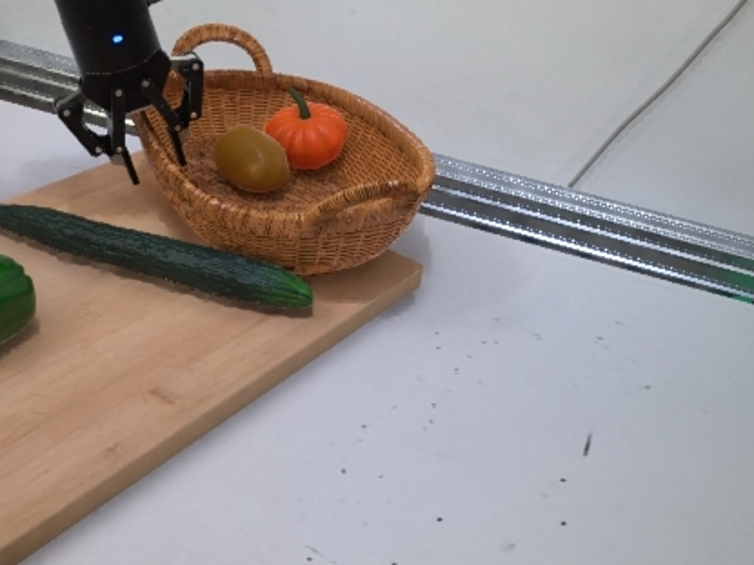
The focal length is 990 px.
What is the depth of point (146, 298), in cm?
84.1
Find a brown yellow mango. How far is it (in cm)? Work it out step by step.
Location: (237, 153)
Endpoints: (224, 132), (278, 187)
Size in pixels = sqrt((278 - 224)^2 + (187 - 132)^2) = 77 px
Physical size ≈ 8.2 cm
Depth = focal length * physical size / size in pixels = 990 * 8.2 / 77 = 105.4 cm
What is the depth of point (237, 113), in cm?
112.7
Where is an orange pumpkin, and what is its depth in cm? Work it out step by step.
Location: (304, 148)
Endpoints: (275, 114), (337, 155)
Size in pixels = sqrt((337 - 275)^2 + (155 - 114)^2) = 74 px
Physical size ≈ 8.0 cm
Depth = focal length * physical size / size in pixels = 990 * 8.0 / 74 = 107.0 cm
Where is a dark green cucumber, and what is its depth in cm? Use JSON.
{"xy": [99, 238], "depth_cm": 85.9}
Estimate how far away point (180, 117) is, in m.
0.923
